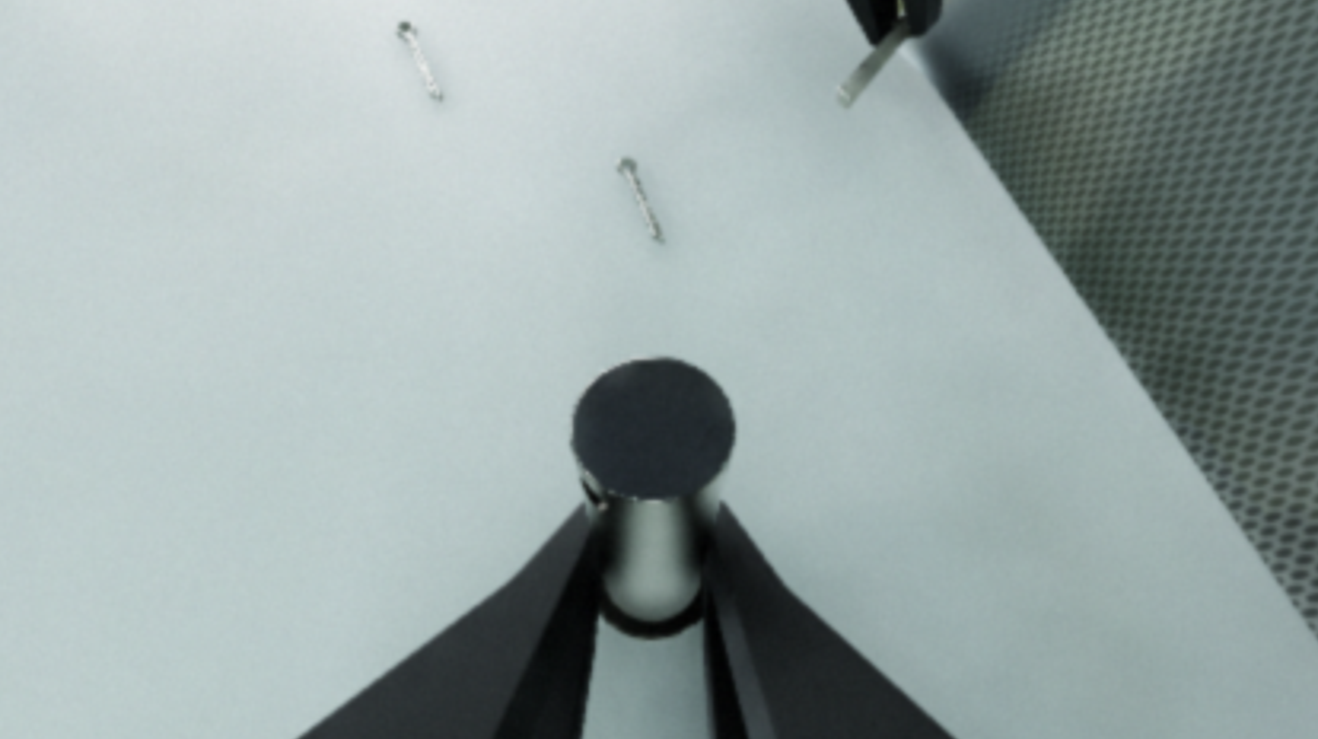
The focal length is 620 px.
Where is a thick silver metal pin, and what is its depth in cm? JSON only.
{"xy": [644, 482], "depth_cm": 6.6}
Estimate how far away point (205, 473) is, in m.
0.146
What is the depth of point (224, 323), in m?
0.169
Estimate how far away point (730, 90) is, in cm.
24.1
